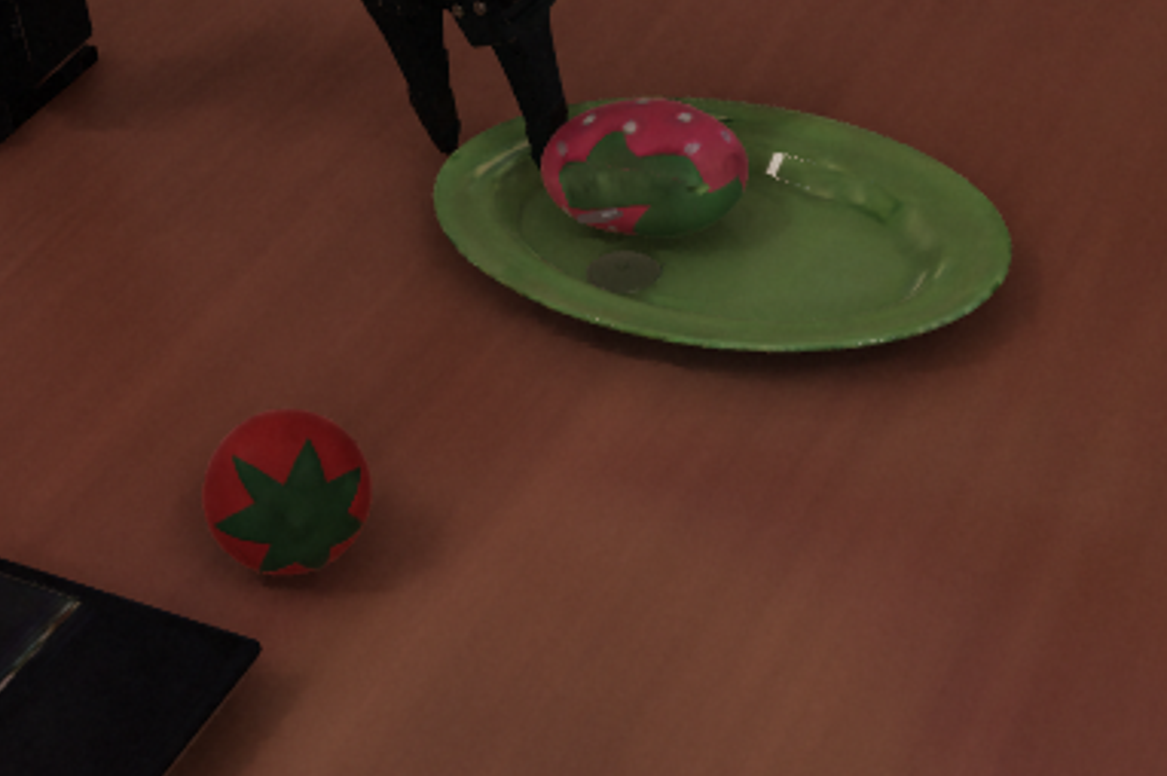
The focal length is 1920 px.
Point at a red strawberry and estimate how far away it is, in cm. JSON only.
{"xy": [276, 487], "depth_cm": 57.7}
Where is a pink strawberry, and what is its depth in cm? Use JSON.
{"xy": [603, 148], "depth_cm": 70.6}
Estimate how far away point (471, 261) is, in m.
0.71
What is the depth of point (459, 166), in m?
0.76
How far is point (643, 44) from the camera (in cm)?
85.4
